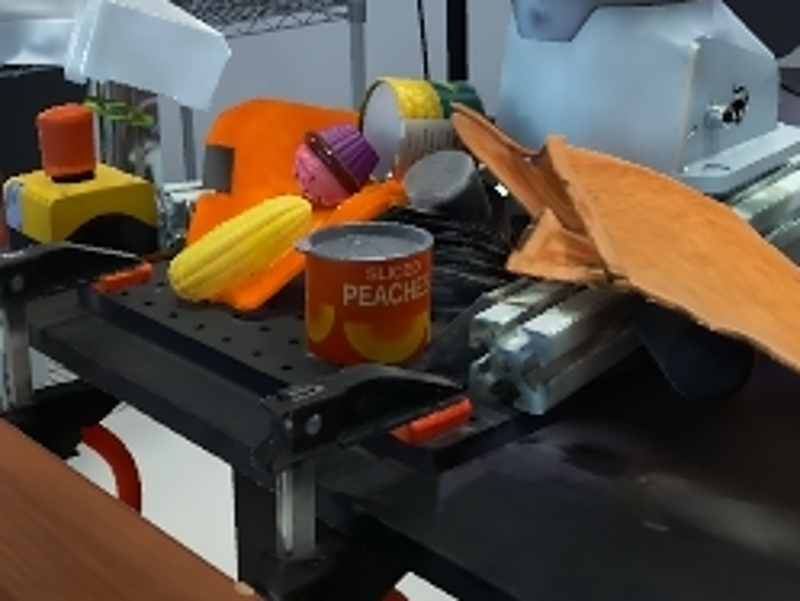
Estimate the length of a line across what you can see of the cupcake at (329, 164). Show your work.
Physical span: about 5.3 cm
Endpoints: (292, 172), (379, 155)
Span in the image = sqrt((379 - 292)^2 + (172 - 155)^2) = 89 px
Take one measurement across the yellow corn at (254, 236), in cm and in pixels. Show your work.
Physical span: about 8.8 cm
Endpoints: (176, 289), (306, 202)
Span in the image = sqrt((306 - 176)^2 + (289 - 202)^2) = 156 px
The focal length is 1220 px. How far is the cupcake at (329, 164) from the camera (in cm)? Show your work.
Depth = focal length * physical span / span in the image = 1220 * 5.3 / 89 = 72.7 cm
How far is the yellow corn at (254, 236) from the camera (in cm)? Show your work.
Depth = focal length * physical span / span in the image = 1220 * 8.8 / 156 = 68.8 cm
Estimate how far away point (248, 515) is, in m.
0.717
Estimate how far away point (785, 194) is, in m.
0.759
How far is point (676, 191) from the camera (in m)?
0.603
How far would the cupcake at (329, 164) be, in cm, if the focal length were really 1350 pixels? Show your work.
Depth = focal length * physical span / span in the image = 1350 * 5.3 / 89 = 80.4 cm
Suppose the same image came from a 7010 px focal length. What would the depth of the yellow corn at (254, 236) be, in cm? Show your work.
Depth = focal length * physical span / span in the image = 7010 * 8.8 / 156 = 395.4 cm
